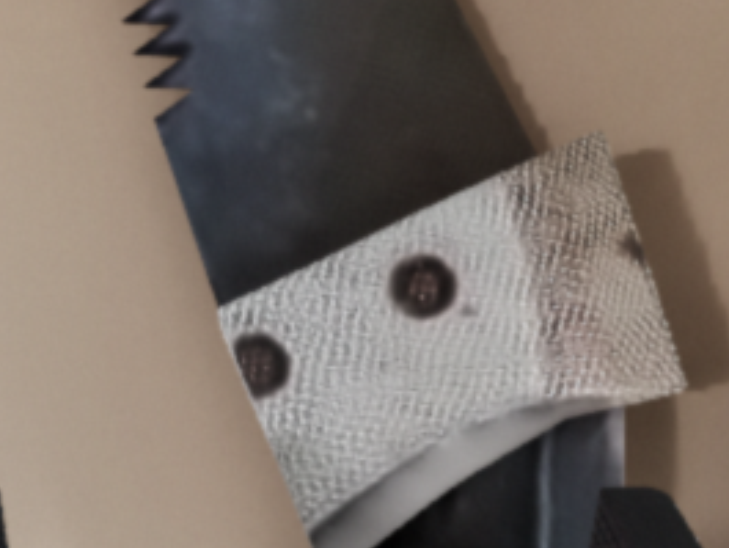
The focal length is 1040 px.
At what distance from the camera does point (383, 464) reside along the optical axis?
0.166 meters

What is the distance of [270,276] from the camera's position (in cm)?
18.7

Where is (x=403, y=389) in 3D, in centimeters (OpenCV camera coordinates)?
(0.6, 1.9, 16.8)

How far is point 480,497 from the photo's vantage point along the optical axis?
0.165 m

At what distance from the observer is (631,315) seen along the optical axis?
0.173 metres

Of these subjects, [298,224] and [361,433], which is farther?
[298,224]

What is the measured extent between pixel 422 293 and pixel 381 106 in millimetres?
42

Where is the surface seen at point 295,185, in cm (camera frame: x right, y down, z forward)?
(-1.3, -1.6, 19.1)

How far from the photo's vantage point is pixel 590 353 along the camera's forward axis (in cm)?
17.1

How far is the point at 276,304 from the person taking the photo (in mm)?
169

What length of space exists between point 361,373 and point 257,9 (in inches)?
2.93

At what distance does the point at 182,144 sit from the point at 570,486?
9.1 centimetres

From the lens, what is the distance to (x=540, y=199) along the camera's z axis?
0.176 meters

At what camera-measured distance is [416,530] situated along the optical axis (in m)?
0.164

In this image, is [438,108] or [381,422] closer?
[381,422]

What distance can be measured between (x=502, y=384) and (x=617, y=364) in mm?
19
